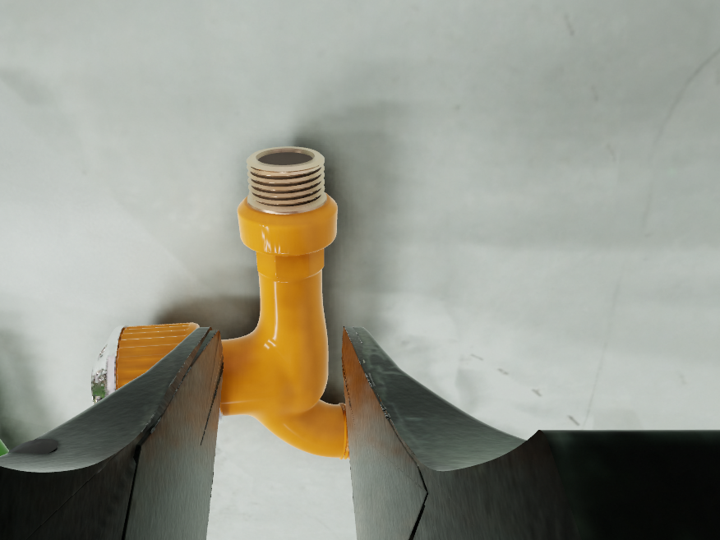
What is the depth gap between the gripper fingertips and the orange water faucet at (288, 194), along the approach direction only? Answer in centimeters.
2.8

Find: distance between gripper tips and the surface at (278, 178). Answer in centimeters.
3.6

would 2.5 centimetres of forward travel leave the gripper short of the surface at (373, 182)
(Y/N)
Y.

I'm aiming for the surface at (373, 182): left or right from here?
right

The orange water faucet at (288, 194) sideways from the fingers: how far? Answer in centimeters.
right 0.3

